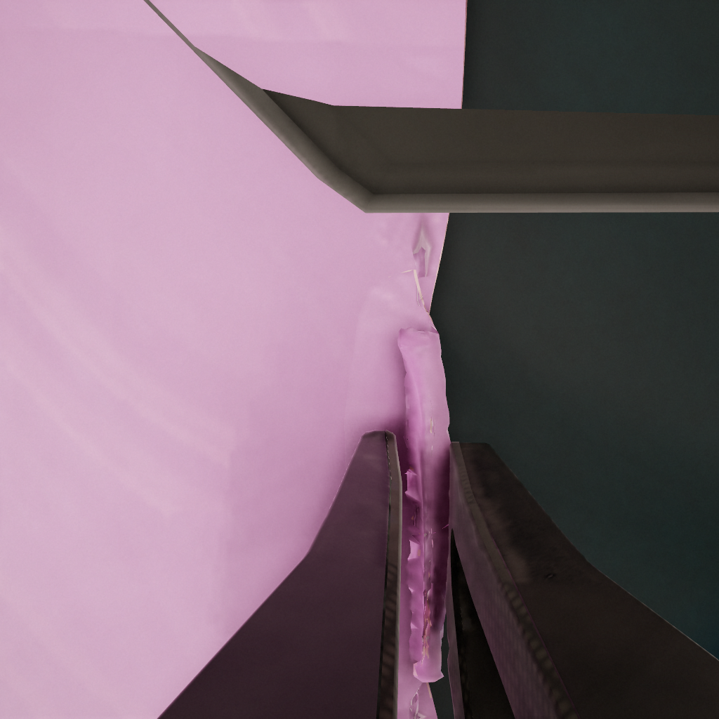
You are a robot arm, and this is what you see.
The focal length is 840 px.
If I'm looking through this camera, how far away is point [557, 575]?
A) 76 millimeters
B) 40 millimeters
A
Need depth of point [614, 36] from the camera.
A) 337 millimeters
B) 231 millimeters
C) 493 millimeters
D) 158 millimeters
D
the depth at point [593, 301]?
A) 80 millimeters
B) 165 millimeters
B
how far apart point [515, 413] and point [614, 36]
A) 36 millimeters
B) 73 millimeters
B
As seen in the photo, which lies farther from the camera: point [0, 418] or point [515, 413]?
A) point [0, 418]
B) point [515, 413]
B
Guess how far point [446, 385] is from the lens.
A) 157 millimeters
B) 98 millimeters
C) 62 millimeters
D) 39 millimeters
A
